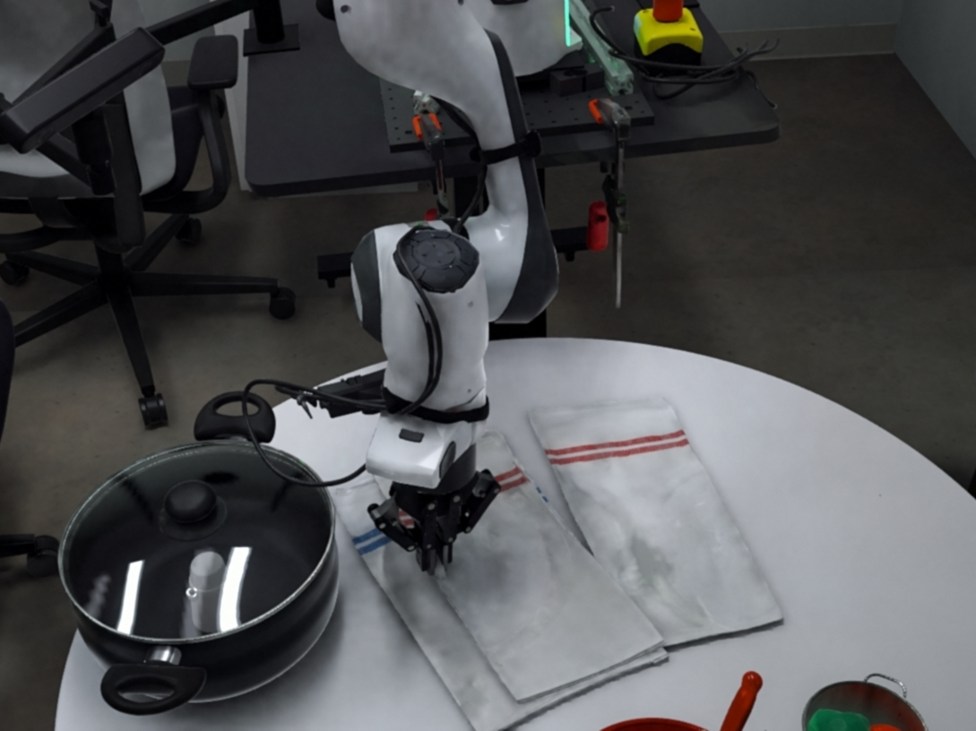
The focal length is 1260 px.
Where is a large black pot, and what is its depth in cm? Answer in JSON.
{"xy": [253, 651], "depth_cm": 105.8}
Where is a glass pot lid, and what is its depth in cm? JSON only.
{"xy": [125, 546], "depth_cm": 109.2}
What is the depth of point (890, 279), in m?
2.753
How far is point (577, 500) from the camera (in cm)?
127.5
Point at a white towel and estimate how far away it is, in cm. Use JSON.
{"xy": [628, 485], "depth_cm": 128.6}
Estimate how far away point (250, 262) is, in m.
2.939
